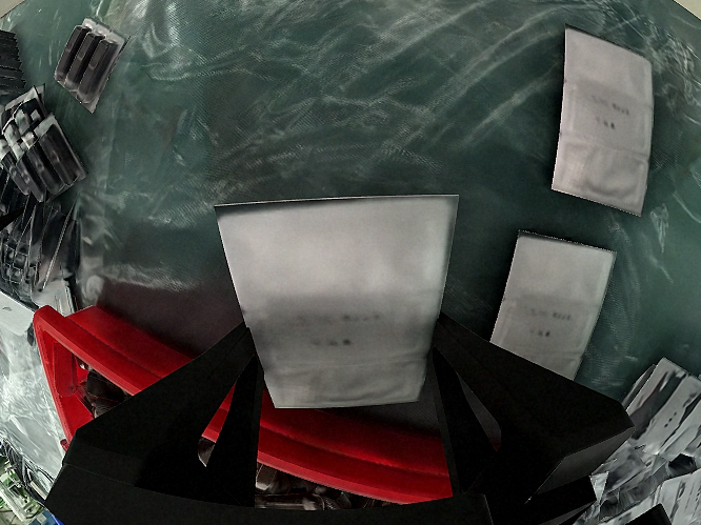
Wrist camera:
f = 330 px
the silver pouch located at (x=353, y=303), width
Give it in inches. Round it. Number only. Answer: 2
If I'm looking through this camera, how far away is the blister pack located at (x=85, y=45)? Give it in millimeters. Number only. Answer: 169
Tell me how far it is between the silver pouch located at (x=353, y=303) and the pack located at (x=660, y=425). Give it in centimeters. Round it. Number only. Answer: 23
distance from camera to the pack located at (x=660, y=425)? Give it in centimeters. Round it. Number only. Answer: 13
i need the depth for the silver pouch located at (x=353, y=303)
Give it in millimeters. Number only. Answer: 93
